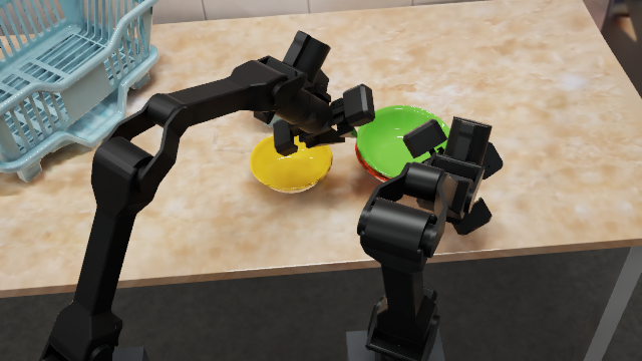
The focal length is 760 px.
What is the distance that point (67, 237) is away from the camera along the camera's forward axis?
4.263 feet

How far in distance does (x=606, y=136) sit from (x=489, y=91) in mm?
240

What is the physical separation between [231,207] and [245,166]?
9.9 centimetres

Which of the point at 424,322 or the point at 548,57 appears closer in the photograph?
the point at 424,322

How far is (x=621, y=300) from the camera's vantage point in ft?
4.799

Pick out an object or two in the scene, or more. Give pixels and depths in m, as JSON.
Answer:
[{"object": "blue dishrack", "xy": [62, 76], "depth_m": 1.511}]

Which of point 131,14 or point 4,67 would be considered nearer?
point 131,14

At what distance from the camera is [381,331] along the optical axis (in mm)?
1071

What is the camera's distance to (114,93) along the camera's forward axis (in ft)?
4.964

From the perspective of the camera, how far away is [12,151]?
1.319 metres

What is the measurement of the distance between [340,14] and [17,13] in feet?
2.224

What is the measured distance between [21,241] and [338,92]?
25.80 inches

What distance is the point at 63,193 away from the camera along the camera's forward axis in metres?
1.370

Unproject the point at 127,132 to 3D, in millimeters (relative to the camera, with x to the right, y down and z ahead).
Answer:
(-247, -61, 977)

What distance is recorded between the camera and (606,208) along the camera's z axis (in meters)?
1.300

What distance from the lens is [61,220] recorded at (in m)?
1.326

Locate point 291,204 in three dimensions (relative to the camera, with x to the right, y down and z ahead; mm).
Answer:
(-52, 41, 1333)

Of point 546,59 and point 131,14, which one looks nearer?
point 131,14
